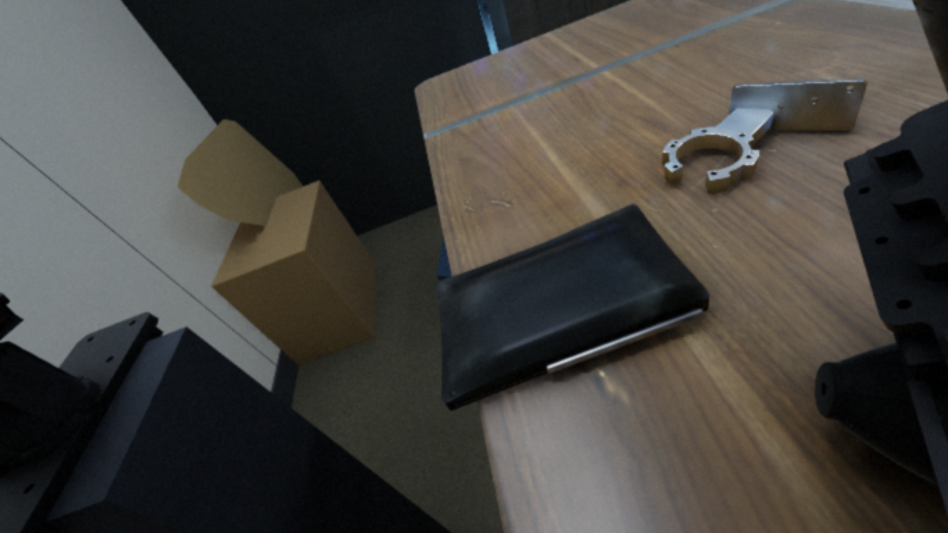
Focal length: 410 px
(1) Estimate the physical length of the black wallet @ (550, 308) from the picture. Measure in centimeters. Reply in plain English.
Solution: It's about 14 cm long.
